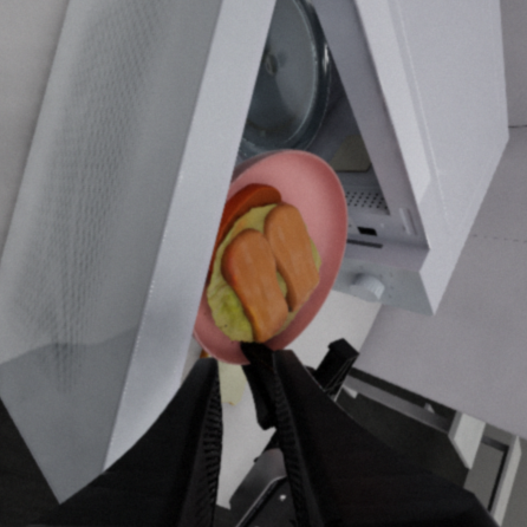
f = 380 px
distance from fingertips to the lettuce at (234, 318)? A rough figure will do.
It's 23 cm.
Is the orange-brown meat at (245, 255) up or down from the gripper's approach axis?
You'd move down.
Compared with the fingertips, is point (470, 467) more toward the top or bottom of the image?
Point (470, 467) is closer to the bottom edge than the fingertips.
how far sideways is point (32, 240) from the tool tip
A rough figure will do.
16 cm to the left, approximately.
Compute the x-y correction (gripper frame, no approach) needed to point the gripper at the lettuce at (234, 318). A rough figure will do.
The gripper should go 1 cm to the left and 9 cm down.
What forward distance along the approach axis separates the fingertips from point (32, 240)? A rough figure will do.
Approx. 18 cm.
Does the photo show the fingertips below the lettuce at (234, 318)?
Yes.
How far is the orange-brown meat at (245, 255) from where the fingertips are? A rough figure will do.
20 cm away.
